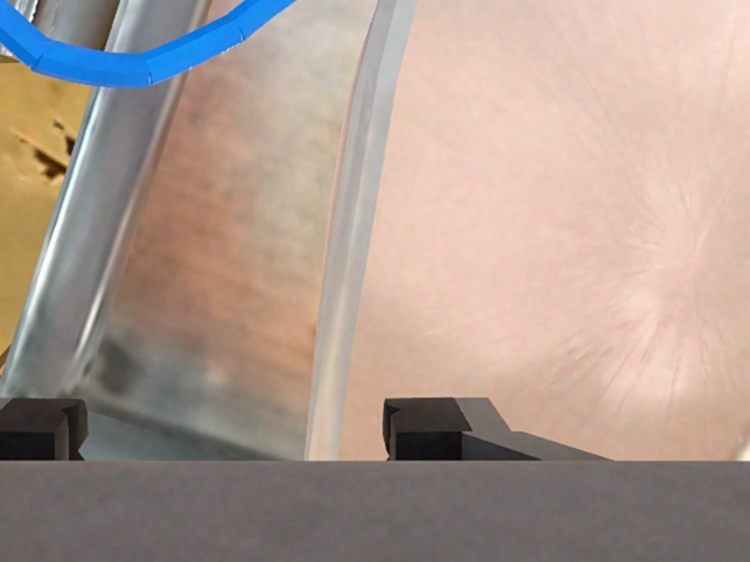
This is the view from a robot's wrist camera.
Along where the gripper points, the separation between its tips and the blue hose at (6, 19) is 144 millimeters.
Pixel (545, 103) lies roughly 220 millimeters from the fingertips.
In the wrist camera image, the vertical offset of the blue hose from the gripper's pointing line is 76 millimeters up.
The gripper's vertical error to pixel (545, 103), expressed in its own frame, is 53 millimeters up.
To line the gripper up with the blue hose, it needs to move 77 millimeters left.
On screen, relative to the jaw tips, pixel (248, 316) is higher.
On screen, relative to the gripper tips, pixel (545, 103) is higher.
